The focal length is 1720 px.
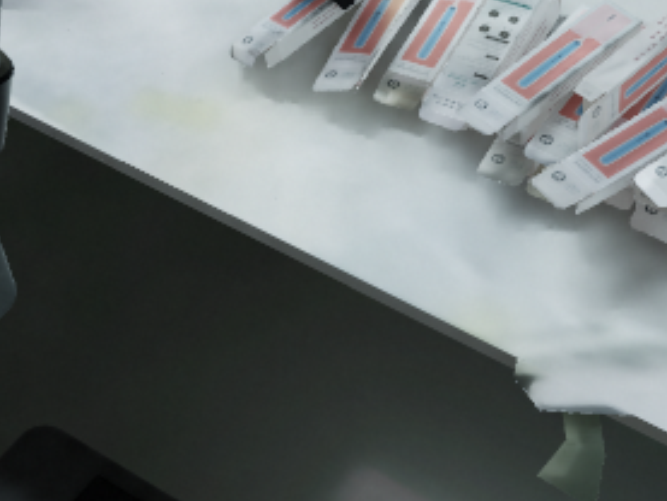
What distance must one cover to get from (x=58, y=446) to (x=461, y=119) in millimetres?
795

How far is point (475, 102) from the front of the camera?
1.579m

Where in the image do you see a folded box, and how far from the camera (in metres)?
(304, 20), 1.722 metres

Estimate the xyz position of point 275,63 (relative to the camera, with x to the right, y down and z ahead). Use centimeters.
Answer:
(-5.8, -18.7, 173.0)

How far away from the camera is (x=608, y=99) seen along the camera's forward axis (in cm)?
155.3

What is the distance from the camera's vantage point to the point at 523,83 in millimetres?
1588

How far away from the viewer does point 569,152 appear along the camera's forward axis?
1.570 meters

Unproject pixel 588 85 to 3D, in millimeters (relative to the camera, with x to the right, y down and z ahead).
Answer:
(232, -150, 1552)

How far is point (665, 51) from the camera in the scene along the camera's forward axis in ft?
5.204

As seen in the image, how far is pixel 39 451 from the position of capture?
7.062 feet

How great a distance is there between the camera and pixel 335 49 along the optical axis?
171.7cm

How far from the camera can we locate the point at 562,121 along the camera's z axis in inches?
62.68
